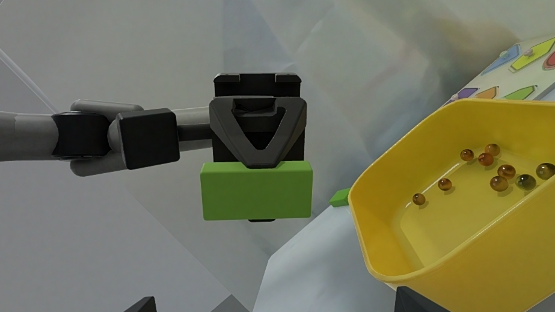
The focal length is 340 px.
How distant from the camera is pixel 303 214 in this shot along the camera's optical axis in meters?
0.183

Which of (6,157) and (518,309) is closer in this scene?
(518,309)

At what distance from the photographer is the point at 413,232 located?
0.334 m

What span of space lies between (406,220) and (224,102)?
245 mm

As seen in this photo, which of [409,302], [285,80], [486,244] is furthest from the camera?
[285,80]

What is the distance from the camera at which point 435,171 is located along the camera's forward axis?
38.0 cm

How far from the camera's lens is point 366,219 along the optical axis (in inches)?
12.94

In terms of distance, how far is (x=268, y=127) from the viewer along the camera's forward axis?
0.749ft

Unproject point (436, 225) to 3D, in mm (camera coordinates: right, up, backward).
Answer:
(148, -65, -314)

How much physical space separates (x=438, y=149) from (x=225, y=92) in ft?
0.840

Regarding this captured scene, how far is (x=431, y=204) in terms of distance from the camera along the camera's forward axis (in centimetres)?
35.0

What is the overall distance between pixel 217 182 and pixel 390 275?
14.2 cm

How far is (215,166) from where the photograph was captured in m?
0.177

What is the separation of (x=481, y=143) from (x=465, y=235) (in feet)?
0.412

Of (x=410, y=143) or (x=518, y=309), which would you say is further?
(x=410, y=143)

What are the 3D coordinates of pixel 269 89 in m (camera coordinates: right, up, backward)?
(-0.006, 0.051, -0.255)

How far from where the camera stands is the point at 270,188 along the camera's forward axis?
0.176 m
